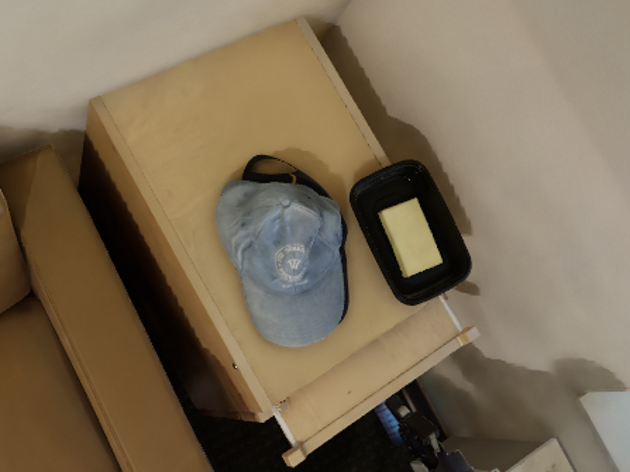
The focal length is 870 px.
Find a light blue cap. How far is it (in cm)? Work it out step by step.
Position in the image: (285, 296)
Opposite edges: (277, 183), (282, 346)
Size in the image = sqrt((282 - 277)^2 + (346 - 183)^2) = 163 px
Actual size: about 24.9 cm
Depth = focal length * actual size / size in the image = 870 * 24.9 / 163 = 132.9 cm
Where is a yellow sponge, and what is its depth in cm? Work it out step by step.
Position in the image: (409, 216)
Opposite edges: (396, 204), (423, 270)
Size in the image = sqrt((423 - 396)^2 + (270 - 204)^2) = 71 px
Actual size: about 11.6 cm
Depth = focal length * actual size / size in the image = 870 * 11.6 / 71 = 142.1 cm
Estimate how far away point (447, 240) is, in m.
1.458
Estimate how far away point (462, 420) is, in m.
1.920
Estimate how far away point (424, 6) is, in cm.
138.7
